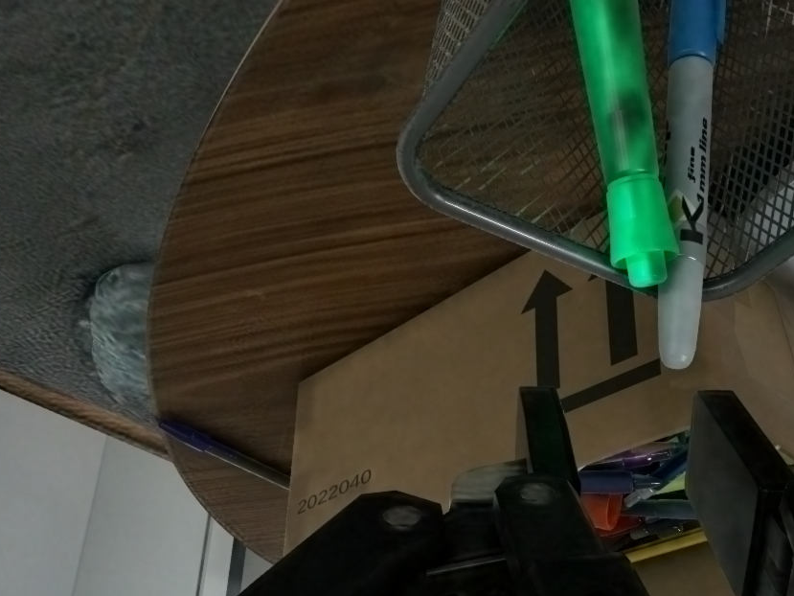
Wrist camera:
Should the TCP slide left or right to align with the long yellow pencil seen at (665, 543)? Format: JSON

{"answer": "right"}

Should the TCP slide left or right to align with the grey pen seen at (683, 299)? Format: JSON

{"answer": "right"}

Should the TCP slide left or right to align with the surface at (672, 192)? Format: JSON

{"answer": "right"}

